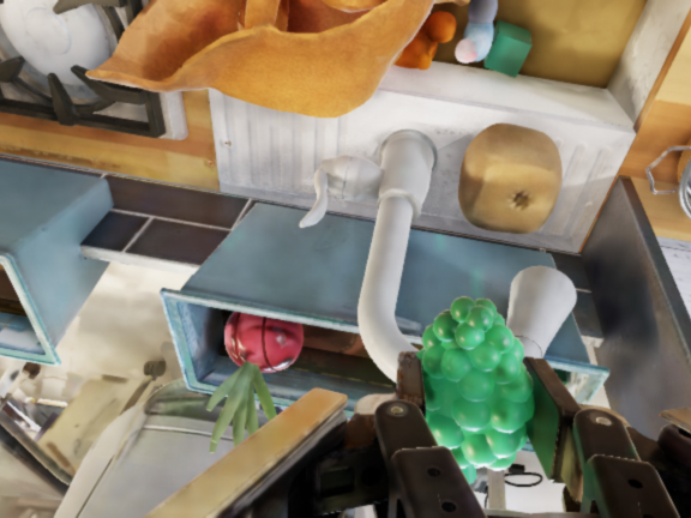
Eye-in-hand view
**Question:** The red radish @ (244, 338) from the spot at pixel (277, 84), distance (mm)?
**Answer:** Straight line: 168mm.

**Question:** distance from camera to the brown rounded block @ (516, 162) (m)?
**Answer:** Close to 0.313m.

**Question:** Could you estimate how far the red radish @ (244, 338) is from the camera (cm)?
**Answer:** 30.8cm from the camera.

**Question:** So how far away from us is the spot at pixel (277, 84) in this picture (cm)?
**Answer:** The depth is 32.9cm.

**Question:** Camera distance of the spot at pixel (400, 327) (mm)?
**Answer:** The spot at pixel (400, 327) sits about 282mm away.

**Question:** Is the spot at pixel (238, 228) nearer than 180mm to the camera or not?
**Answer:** Nope.

